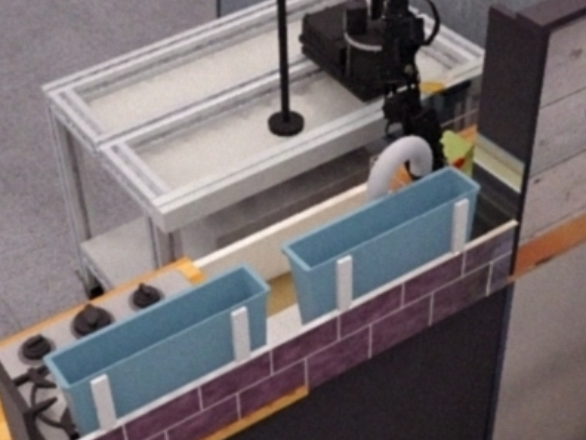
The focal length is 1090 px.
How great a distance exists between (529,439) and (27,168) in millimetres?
1369

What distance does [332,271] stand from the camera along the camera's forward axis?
1.23 meters

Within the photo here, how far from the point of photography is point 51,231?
2.37 metres

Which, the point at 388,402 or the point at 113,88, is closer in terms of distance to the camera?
the point at 388,402

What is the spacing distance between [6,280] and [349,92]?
0.86 metres

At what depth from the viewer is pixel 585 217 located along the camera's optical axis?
1.54 m

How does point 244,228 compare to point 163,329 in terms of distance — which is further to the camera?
point 244,228

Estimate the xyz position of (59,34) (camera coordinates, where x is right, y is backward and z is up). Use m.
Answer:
(-0.655, -3.030, 0.521)

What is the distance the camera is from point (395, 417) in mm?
1485

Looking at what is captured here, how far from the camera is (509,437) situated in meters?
1.71

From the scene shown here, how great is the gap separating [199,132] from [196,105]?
0.05 meters

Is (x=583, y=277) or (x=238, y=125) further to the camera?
(x=238, y=125)

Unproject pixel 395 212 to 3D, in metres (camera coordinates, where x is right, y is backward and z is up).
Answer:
(0.122, -1.319, 0.009)

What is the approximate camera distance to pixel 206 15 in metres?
3.08

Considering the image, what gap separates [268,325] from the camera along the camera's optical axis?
139.3 centimetres

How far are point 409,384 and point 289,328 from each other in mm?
192

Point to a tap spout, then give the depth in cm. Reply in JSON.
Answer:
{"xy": [404, 145], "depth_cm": 130.2}

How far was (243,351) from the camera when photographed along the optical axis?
1.21 metres
